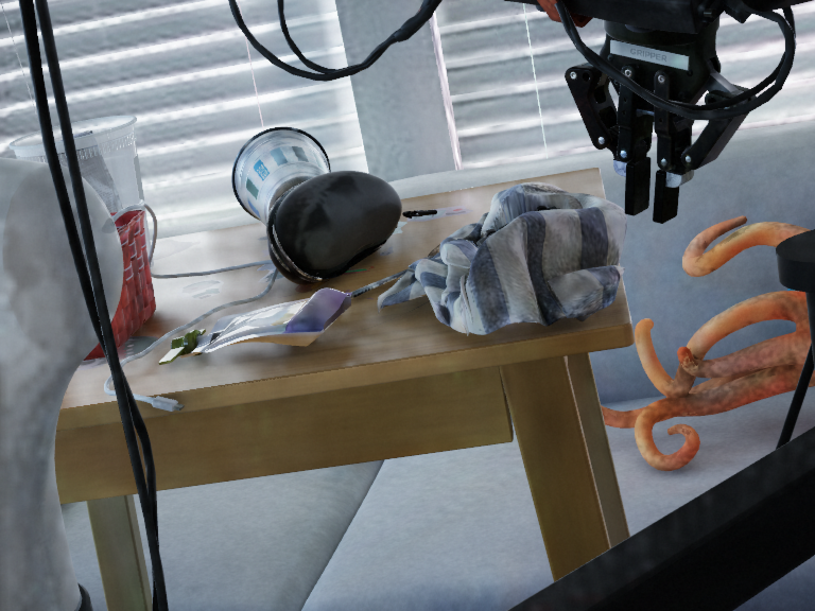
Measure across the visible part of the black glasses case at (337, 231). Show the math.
Actual size ≈ 8.1 cm
Edges: (303, 182), (358, 261)
Size in pixels = √((358 - 303)² + (261 - 182)²) = 96 px
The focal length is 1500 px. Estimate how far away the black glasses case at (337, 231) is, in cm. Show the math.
Distance = focal length · actual size / size in pixels = 1500 · 8.1 / 96 = 126.6 cm
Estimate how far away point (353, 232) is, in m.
1.24
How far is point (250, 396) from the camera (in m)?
1.01
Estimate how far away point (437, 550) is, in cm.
191.5
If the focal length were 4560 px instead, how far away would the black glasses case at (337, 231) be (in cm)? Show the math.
Distance = focal length · actual size / size in pixels = 4560 · 8.1 / 96 = 384.8 cm
